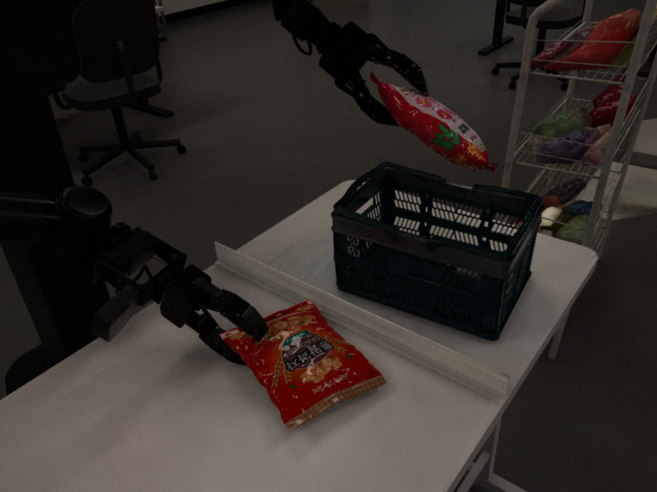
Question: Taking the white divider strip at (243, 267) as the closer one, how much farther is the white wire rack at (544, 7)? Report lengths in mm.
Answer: 302 millimetres

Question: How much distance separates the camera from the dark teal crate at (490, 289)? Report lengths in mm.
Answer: 843 millimetres

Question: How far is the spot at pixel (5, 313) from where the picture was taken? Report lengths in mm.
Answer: 2228 millimetres

